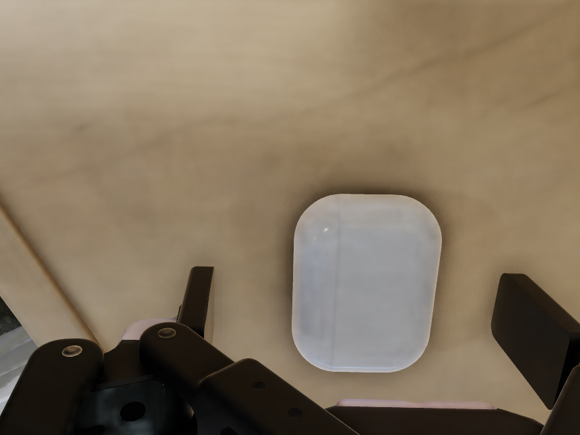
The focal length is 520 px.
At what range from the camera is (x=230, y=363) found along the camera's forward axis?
3.97 inches

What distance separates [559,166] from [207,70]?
0.373ft

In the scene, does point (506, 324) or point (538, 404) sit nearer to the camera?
point (506, 324)

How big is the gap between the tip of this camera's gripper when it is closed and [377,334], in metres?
0.021

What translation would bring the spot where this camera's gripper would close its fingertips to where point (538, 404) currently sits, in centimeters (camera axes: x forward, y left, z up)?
(2.6, -7.3, -5.0)

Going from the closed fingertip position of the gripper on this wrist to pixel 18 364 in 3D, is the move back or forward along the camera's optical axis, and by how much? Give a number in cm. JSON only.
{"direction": "forward", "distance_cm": 46.7}

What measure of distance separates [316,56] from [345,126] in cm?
2.3

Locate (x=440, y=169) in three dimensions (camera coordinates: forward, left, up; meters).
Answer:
(0.166, -0.048, 0.015)

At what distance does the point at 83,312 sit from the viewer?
180 millimetres

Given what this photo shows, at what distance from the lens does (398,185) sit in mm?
167

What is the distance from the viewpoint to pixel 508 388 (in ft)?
0.641

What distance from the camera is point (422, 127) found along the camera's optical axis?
0.161m

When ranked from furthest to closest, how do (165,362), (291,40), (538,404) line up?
(538,404) → (291,40) → (165,362)

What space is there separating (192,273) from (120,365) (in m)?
0.041

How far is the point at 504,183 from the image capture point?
0.168 m

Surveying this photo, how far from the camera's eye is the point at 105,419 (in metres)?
0.104

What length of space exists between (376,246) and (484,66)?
6.2 cm

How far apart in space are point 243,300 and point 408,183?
0.069 m

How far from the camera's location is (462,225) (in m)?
0.172

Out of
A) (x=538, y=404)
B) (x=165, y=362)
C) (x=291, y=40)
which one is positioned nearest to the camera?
(x=165, y=362)

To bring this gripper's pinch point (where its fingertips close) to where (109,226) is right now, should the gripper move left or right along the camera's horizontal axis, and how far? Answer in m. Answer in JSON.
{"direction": "left", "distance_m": 0.080}

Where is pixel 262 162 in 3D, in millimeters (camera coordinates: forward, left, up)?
(163, 9, 18)

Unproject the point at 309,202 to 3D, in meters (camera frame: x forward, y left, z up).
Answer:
(0.168, -0.006, 0.005)

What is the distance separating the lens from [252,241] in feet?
0.566

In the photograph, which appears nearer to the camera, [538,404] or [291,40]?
[291,40]

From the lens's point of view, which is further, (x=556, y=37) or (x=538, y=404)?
(x=538, y=404)

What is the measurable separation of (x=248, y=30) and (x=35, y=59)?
0.211 feet
